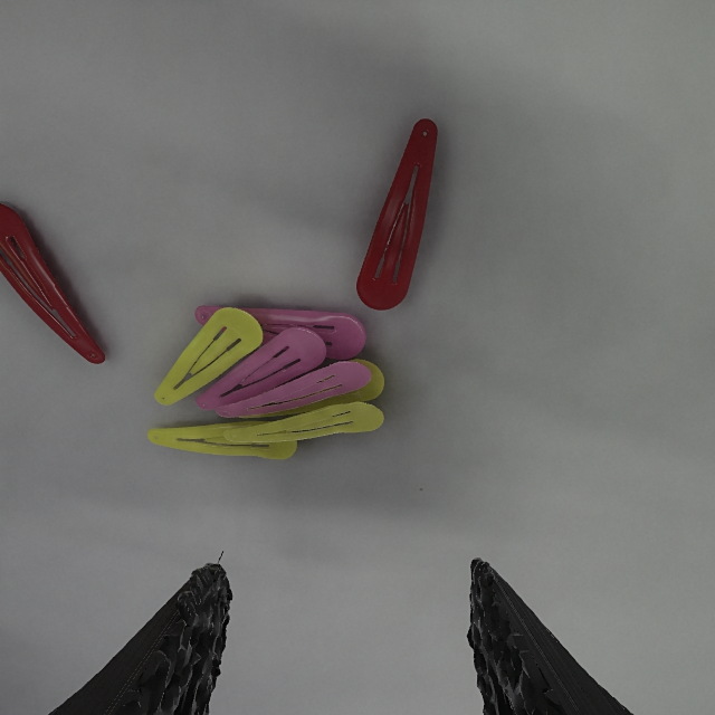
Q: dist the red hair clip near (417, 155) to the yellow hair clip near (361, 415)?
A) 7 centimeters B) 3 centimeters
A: A)
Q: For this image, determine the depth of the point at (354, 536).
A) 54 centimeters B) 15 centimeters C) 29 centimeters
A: B)
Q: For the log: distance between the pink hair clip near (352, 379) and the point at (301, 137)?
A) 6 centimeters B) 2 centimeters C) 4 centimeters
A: A)
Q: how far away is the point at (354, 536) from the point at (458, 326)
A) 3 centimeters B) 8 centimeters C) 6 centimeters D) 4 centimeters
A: B)
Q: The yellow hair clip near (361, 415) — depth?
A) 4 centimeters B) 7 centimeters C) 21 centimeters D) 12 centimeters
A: D)
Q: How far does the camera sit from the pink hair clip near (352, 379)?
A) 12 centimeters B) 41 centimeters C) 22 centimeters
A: A)
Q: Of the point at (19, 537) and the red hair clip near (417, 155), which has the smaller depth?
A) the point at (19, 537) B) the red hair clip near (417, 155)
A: B)
